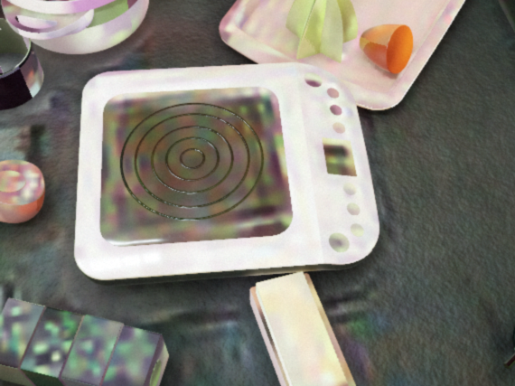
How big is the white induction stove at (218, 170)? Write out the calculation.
Real size ~ 18.3 cm
Opposite edges: (77, 181), (368, 160)
Size in the image = sqrt((368 - 77)**2 + (181 - 160)**2) = 292 px
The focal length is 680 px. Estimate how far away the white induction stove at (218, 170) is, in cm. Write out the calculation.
Distance from the camera = focal length * real size / size in the image = 680 * 18.3 / 292 = 42.6 cm
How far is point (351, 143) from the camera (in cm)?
44.6
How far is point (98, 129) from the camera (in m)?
0.432
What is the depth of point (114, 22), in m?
0.481
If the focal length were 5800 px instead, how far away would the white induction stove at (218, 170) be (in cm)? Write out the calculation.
Distance from the camera = focal length * real size / size in the image = 5800 * 18.3 / 292 = 363.5 cm
